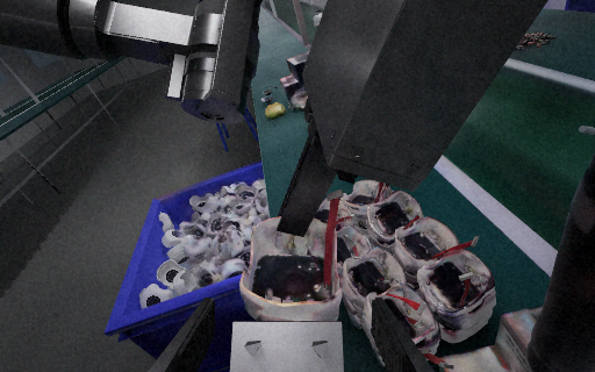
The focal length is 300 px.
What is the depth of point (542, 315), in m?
0.18
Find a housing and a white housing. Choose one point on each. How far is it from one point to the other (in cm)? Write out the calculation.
Housing: pixel (467, 265), depth: about 40.3 cm
White housing: pixel (409, 213), depth: about 51.1 cm
Offset in the image plane: about 7.2 cm
Depth offset = 51.1 - 40.3 = 10.8 cm
Total distance = sqrt(offset in the image plane^2 + depth offset^2) = sqrt(7.2^2 + 10.8^2) = 13.0 cm
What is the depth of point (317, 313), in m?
0.18
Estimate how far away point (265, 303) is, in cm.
17.8
